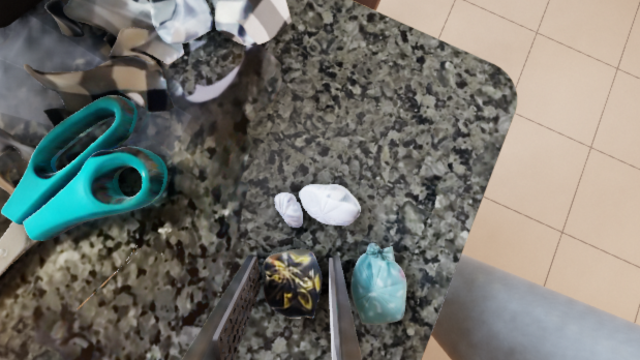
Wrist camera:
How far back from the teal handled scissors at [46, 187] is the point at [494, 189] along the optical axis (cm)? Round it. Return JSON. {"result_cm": 81}
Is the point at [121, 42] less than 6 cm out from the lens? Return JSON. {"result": false}
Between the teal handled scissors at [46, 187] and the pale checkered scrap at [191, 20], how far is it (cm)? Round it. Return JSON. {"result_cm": 14}
